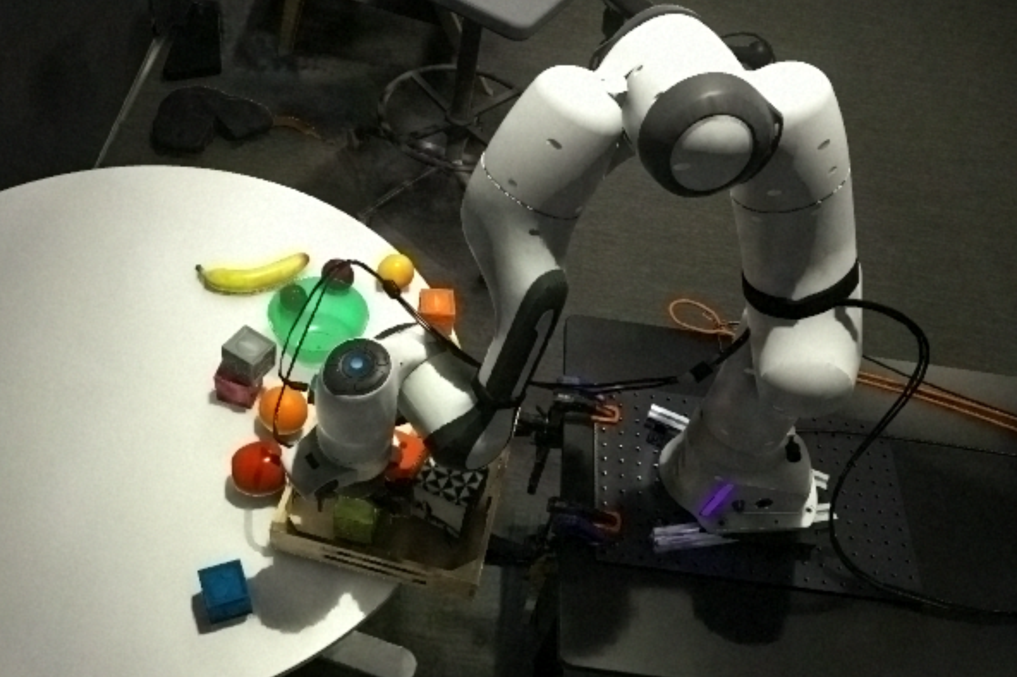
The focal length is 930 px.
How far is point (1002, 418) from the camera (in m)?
1.484
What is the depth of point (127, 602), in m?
1.193
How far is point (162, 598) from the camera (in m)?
1.200
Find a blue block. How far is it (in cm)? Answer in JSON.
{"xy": [227, 605], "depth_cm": 116.5}
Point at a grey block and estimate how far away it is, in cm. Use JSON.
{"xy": [244, 361], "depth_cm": 130.8}
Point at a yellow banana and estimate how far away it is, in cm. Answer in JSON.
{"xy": [225, 282], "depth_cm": 148.8}
